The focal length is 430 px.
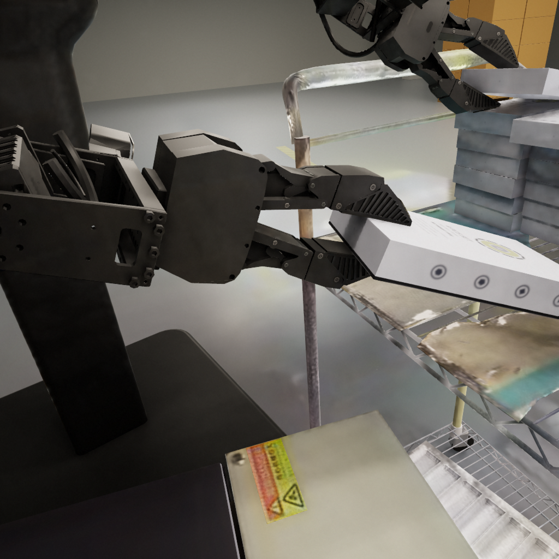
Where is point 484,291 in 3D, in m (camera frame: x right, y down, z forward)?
(0.143, 0.008, 0.299)

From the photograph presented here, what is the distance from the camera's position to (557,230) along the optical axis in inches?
23.72

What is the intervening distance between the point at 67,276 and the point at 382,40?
50.5 cm

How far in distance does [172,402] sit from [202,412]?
84 millimetres

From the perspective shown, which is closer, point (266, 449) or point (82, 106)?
point (266, 449)

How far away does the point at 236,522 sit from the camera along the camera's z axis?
1.113ft

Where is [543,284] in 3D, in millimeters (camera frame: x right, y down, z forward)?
(189, 3, 305)

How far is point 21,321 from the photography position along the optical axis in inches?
27.65

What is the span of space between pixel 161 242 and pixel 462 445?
1.170 m

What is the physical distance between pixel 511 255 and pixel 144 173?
0.282m

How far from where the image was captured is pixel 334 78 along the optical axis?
2.160 feet

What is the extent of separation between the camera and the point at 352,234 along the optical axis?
32.5 cm

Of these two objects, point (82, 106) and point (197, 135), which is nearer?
point (197, 135)

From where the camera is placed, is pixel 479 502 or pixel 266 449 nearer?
pixel 266 449

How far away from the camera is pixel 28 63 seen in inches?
17.18

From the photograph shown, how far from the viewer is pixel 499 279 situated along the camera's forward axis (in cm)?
29.7

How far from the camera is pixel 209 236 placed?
24.7 centimetres
